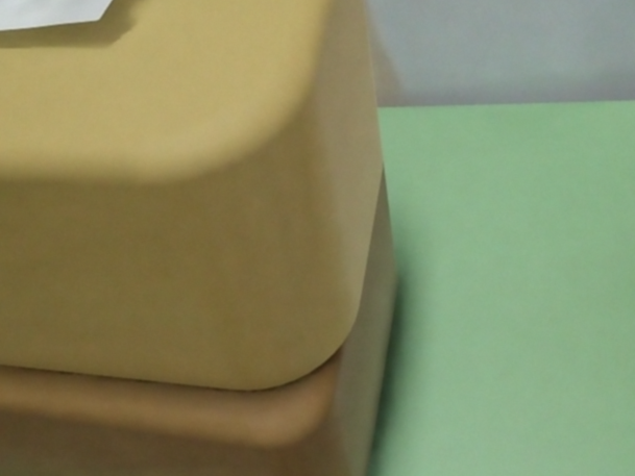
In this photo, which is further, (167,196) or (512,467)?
(512,467)

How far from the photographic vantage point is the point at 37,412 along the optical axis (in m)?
0.191

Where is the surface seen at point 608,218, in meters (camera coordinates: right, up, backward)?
(0.097, 0.007, -0.282)

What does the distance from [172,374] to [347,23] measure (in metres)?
0.085

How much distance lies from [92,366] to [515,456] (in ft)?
0.402

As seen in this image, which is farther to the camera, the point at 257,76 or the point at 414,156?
the point at 414,156

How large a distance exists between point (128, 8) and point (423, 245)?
15.9cm

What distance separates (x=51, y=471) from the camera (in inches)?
8.77

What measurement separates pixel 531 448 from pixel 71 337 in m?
0.134

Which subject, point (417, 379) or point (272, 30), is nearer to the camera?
point (272, 30)

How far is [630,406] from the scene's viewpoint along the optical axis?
0.240 metres

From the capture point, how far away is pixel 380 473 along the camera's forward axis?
9.33 inches

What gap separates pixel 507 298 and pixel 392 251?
4.1 centimetres

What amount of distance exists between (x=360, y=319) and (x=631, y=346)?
0.093 metres

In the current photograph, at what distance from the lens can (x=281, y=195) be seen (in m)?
0.140

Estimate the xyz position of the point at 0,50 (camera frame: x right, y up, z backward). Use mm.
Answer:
(-60, 36, -151)

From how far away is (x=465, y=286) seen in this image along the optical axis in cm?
27.3

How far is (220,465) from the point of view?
191 millimetres

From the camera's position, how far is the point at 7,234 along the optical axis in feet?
0.484

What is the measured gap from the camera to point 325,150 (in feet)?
0.489

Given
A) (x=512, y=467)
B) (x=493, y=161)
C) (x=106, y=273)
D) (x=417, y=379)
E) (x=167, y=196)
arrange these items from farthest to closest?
1. (x=493, y=161)
2. (x=417, y=379)
3. (x=512, y=467)
4. (x=106, y=273)
5. (x=167, y=196)

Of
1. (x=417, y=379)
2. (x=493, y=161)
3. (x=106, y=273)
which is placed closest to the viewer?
(x=106, y=273)

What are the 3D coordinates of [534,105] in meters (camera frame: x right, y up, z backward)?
(0.082, 0.051, -0.320)
